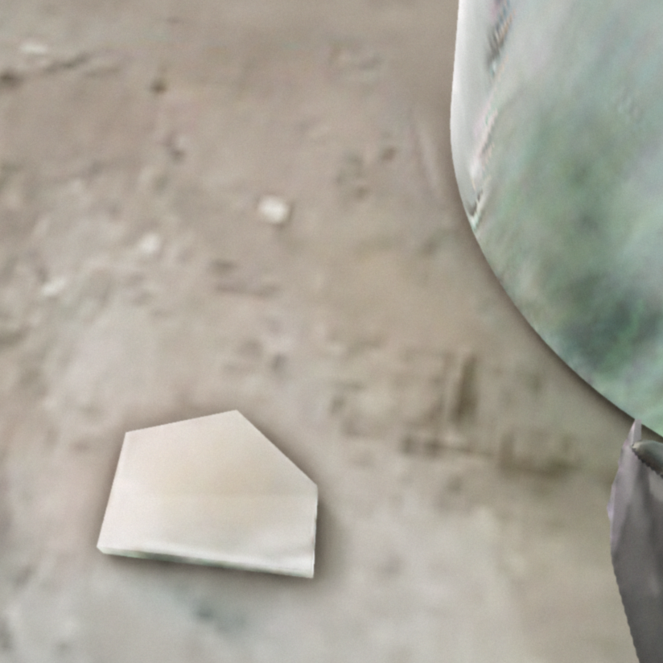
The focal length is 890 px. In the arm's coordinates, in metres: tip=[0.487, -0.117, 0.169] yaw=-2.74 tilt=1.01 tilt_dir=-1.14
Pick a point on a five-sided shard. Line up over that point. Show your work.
Five-sided shard: at (212, 494)
Going straight down, the gripper lands at: (303, 639)
Offset right in the image ≈ -0.024 m
Offset up in the image ≈ 0.037 m
Image right, in the arm's axes = (cos(yaw), sin(yaw)) = (cos(-2.74), sin(-2.74)) = (-0.920, -0.391)
Image up, in the arm's axes = (-sin(yaw), cos(yaw)) = (0.391, -0.920)
Move = offset right * image right + offset up * image up = -0.024 * (-0.920, -0.391) + 0.037 * (0.391, -0.920) = (0.037, -0.025) m
New position = tip + move = (0.487, -0.117) + (0.037, -0.025) = (0.524, -0.142) m
Length of the move = sqrt(0.037^2 + (-0.025)^2) = 0.045 m
Lined up before moving (within 0.02 m)? 0.045 >= 0.02, so no
